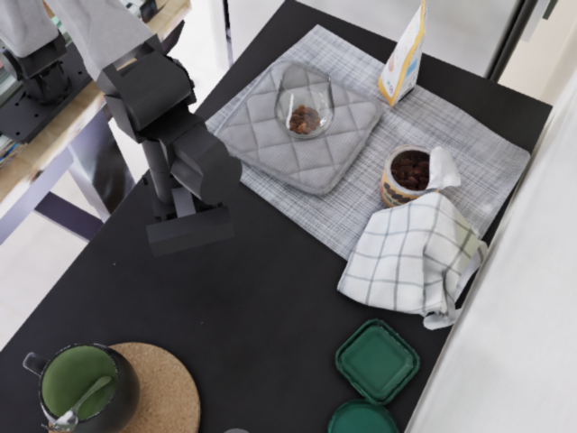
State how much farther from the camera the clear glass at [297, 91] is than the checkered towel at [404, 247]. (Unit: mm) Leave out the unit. 147
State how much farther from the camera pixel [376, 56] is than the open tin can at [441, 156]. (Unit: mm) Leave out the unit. 187
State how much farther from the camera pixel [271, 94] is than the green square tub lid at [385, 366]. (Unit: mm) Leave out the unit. 201
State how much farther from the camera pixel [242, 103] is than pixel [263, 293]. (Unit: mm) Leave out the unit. 145
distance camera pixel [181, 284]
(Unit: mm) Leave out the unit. 850
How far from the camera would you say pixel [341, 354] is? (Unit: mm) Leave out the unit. 805
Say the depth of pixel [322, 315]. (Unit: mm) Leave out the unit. 831
